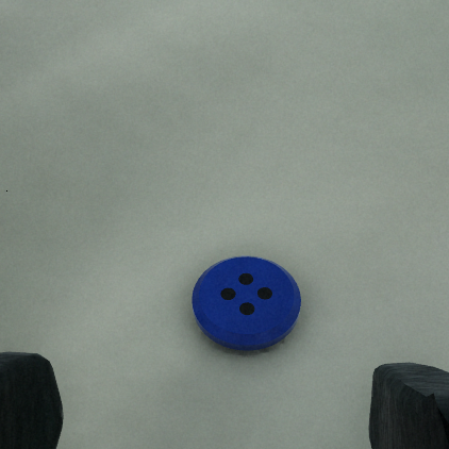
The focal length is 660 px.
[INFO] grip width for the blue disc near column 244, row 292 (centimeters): 2.2
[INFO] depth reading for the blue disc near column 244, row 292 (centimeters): 13.2
